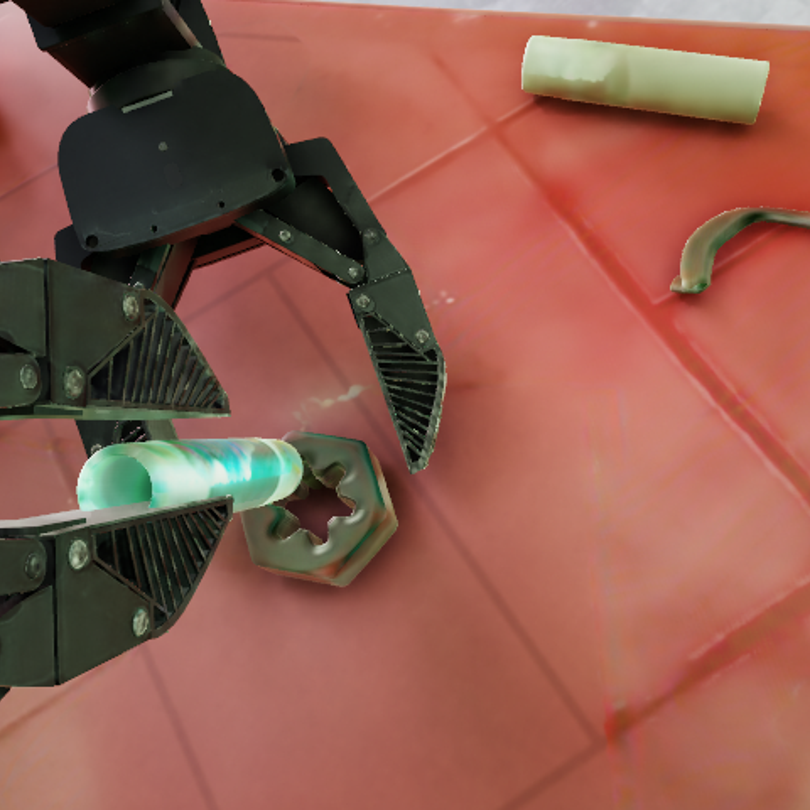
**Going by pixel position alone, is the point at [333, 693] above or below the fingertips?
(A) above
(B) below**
(B)

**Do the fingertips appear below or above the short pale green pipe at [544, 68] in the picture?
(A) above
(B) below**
(B)

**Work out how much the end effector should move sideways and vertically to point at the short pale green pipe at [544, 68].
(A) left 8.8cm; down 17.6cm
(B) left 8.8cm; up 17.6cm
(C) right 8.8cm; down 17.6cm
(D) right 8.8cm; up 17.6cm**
(D)

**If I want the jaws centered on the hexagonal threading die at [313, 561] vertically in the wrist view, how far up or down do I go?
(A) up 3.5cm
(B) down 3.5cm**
(B)

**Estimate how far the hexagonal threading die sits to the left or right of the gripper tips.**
right 0.4cm

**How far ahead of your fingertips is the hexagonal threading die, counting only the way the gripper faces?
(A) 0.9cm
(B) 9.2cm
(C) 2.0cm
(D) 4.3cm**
(B)

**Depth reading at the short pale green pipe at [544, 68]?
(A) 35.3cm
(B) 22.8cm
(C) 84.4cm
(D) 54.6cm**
(A)

